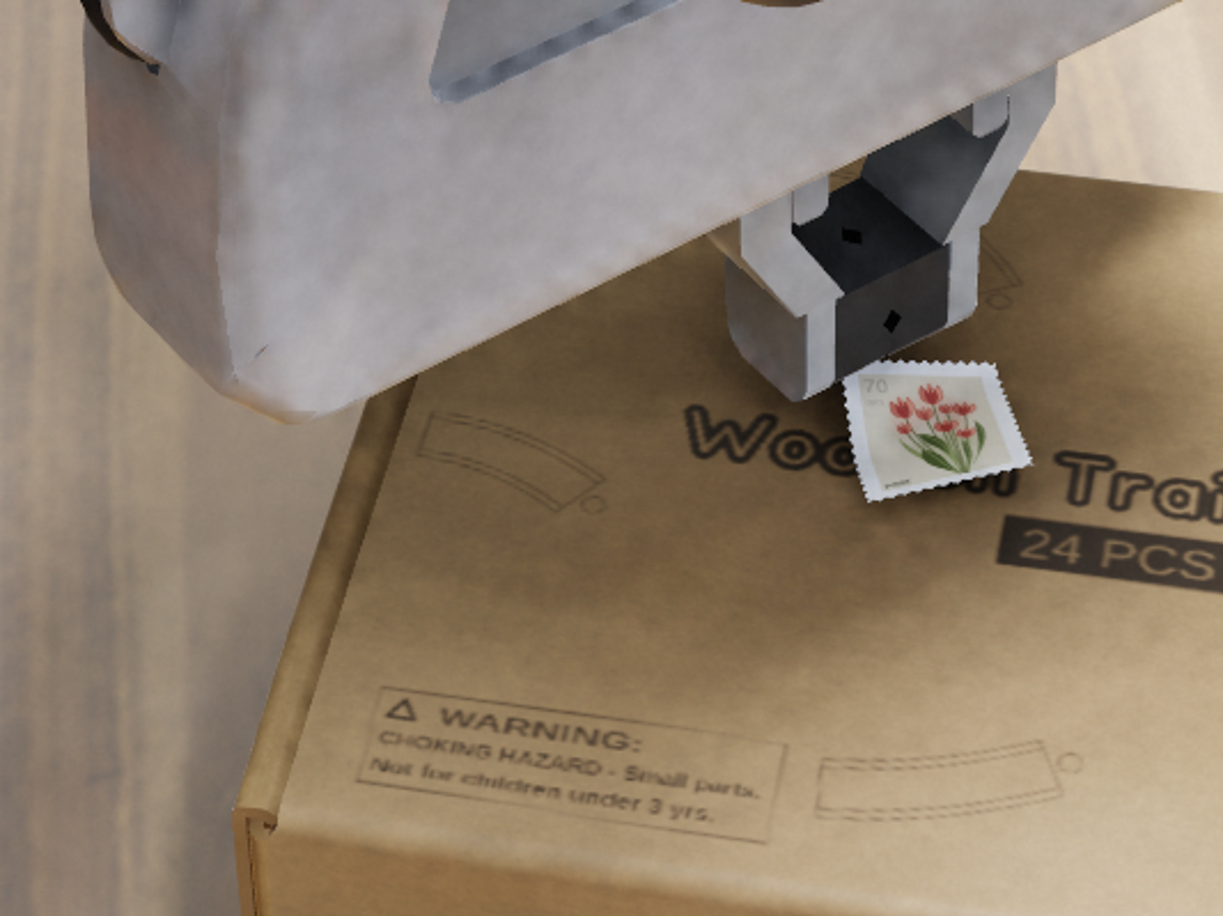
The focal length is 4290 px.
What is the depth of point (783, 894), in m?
0.52
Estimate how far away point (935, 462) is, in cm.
56.6
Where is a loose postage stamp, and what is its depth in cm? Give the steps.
Location: (914, 444)
Edges: (851, 437), (1004, 401)
Size in the image = √((1004 − 851)² + (437 − 401)²) = 157 px
True size ≈ 2.2 cm
Distance from the camera = focal length × true size ÷ size in the image = 4290 × 2.2 ÷ 157 = 60.1 cm
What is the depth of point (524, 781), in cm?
53.3
